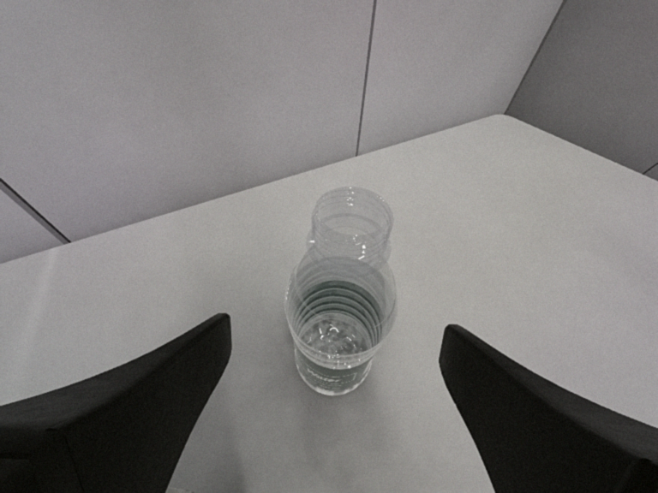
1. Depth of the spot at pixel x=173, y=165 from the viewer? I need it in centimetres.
31.1
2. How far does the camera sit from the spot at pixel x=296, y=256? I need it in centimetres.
29.0
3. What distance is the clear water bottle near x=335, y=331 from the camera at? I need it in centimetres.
11.2
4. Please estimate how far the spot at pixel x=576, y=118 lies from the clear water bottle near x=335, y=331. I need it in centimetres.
66.4
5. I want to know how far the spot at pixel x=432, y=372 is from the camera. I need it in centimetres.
21.5
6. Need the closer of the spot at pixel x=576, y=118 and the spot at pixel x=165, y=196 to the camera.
spot at pixel x=165, y=196
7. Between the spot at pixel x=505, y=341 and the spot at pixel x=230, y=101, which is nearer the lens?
spot at pixel x=505, y=341
